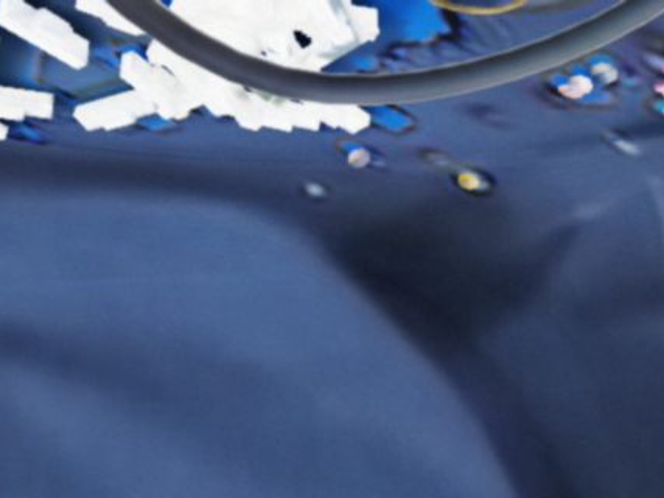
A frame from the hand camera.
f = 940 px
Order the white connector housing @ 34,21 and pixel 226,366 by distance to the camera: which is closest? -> the white connector housing @ 34,21
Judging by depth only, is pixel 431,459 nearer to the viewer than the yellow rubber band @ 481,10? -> nope
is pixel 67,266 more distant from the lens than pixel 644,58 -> yep
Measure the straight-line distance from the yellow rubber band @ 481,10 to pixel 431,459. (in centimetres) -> ~17.1 centimetres
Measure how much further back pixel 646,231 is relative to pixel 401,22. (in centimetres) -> ~10.2 centimetres
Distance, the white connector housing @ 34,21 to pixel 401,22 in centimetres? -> ~10.6 centimetres
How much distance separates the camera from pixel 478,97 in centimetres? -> ~32.0 centimetres
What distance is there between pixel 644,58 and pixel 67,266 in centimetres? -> ~22.1 centimetres
